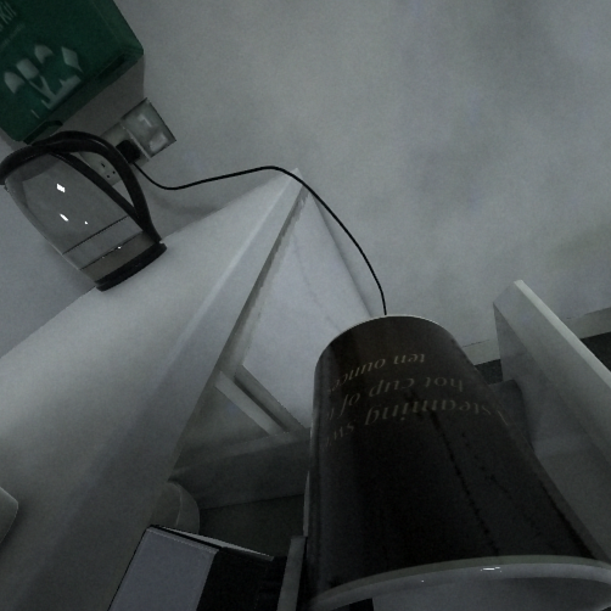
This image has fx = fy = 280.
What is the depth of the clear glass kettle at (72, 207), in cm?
49.5
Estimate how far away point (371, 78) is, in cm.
57.0
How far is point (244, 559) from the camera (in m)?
0.19
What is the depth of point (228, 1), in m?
0.51
